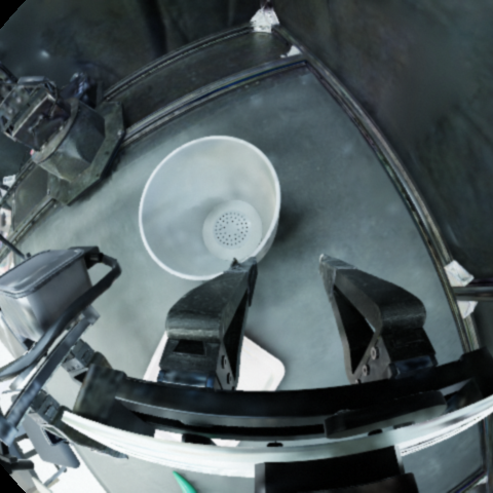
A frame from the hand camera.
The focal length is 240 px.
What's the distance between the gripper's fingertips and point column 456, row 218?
23.2 centimeters
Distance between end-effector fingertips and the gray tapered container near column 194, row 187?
15.8 centimeters
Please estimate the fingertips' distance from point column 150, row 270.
22.4 centimeters
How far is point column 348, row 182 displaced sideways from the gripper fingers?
right 9.3 centimeters
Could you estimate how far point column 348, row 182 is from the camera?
29.3 centimeters
